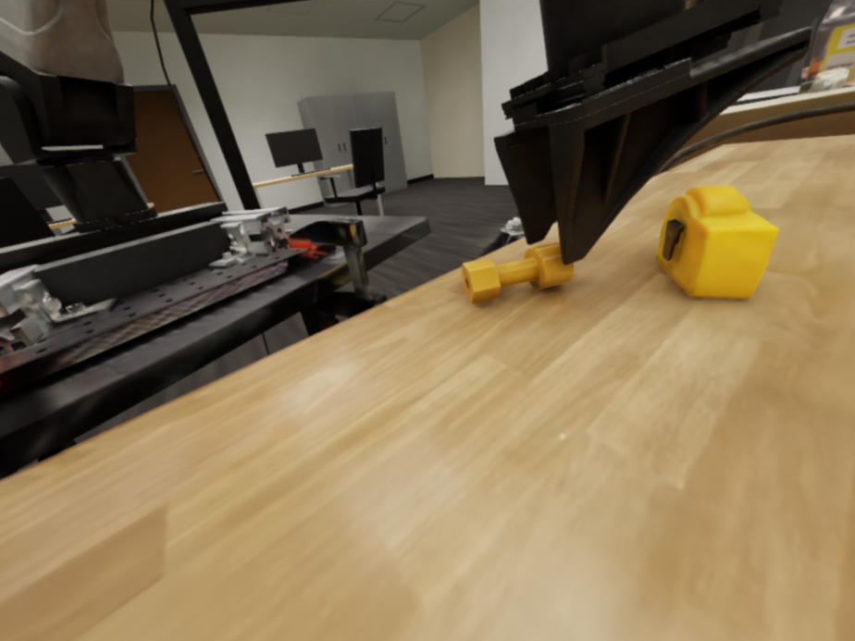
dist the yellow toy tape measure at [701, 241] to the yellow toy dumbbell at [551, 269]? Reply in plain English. Straight-line distance, the yellow toy tape measure at [701, 241] to the yellow toy dumbbell at [551, 269]: 7.3 centimeters.
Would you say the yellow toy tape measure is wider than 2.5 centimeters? yes
